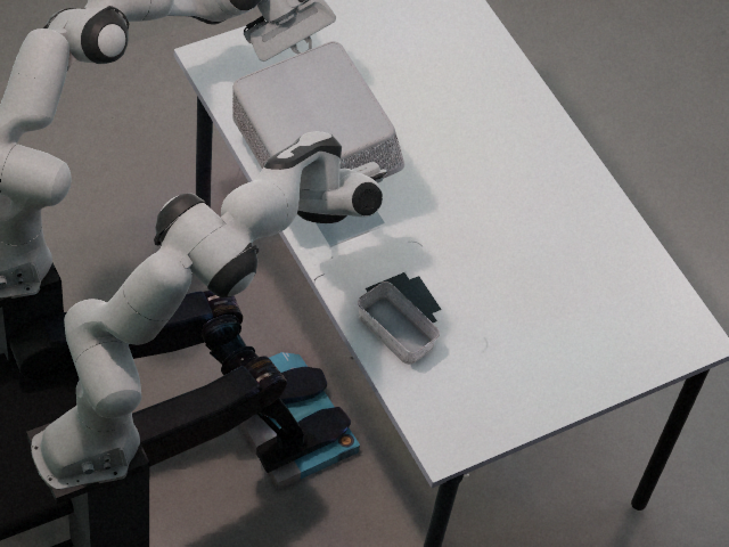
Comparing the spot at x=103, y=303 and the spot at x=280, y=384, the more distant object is the spot at x=280, y=384.
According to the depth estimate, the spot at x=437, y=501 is 13.3 feet from the camera.
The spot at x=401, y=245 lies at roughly 14.0 feet from the camera.
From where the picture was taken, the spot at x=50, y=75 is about 12.7 feet away.
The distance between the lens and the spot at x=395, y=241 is 14.0 feet.
